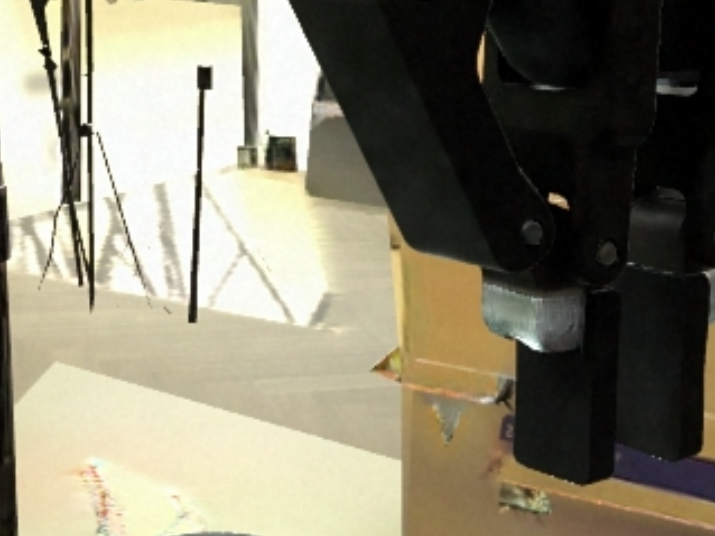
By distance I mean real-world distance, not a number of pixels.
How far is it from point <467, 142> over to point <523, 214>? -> About 0.7 inches
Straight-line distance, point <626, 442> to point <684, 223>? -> About 1.9 inches
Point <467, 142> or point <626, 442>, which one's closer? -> Point <467, 142>
